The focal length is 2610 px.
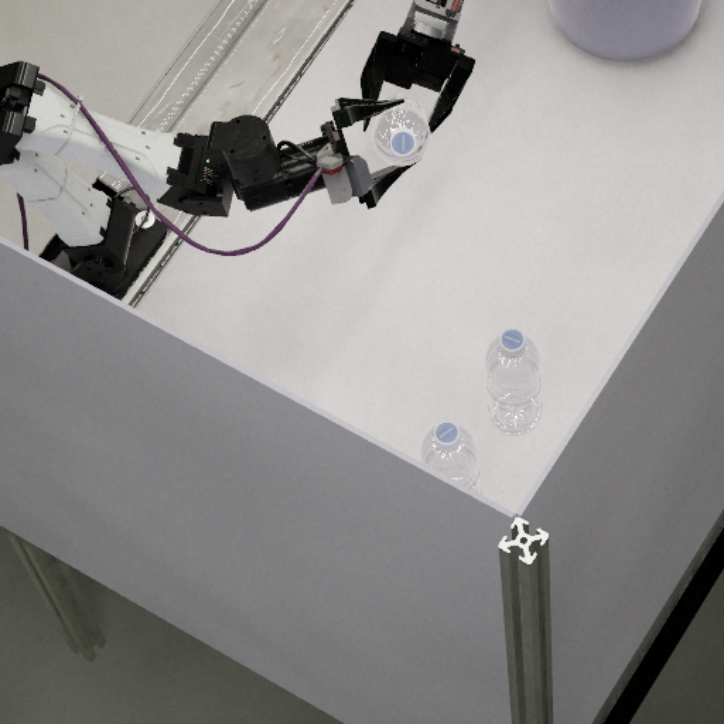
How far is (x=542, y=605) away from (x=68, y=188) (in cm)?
103.9

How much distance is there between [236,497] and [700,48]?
1.13m

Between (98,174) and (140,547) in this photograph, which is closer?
(140,547)

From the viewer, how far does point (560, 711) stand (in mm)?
2734

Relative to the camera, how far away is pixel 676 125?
3.27 meters

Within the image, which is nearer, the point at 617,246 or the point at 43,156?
the point at 43,156

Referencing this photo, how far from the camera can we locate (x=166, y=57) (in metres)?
3.35

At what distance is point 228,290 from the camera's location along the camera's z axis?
3224 mm

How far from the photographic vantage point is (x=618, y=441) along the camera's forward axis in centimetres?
229.8

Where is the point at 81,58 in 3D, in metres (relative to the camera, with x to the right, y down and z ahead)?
(-0.362, -0.391, 3.359)

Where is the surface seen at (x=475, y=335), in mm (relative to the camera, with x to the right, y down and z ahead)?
(139, -32, 3173)

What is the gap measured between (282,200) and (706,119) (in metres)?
0.64

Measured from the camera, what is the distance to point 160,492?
2.63 metres

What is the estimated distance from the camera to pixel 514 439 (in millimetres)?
3113

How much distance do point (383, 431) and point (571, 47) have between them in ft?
1.90

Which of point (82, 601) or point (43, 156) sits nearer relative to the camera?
point (43, 156)

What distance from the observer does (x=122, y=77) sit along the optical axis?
3343 mm
